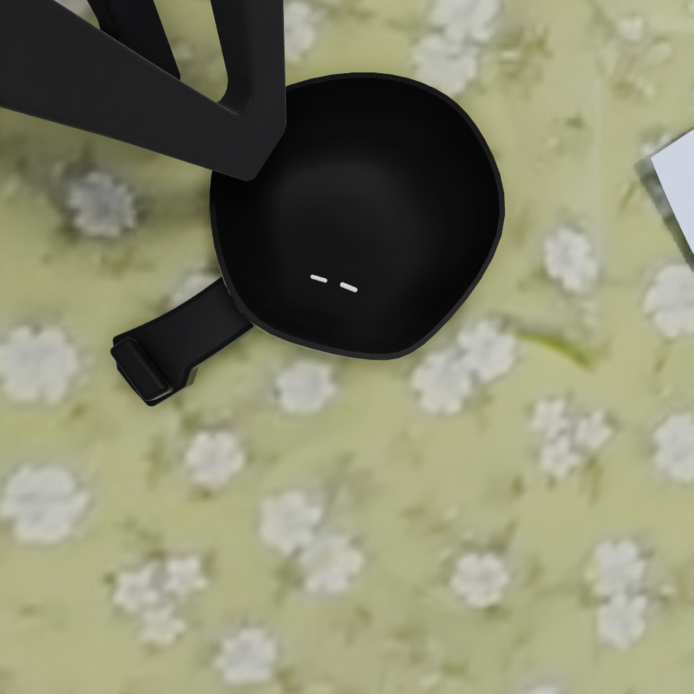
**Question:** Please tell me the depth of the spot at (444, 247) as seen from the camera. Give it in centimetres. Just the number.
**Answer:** 11.1

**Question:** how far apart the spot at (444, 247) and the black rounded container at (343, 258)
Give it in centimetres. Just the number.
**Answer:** 2.9

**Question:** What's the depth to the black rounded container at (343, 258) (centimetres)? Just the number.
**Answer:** 11.3

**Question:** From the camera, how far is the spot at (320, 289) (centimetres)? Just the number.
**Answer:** 11.2

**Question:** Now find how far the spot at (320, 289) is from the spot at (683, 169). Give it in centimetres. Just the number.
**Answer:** 11.8

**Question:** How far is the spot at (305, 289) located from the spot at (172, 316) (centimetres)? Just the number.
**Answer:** 3.6

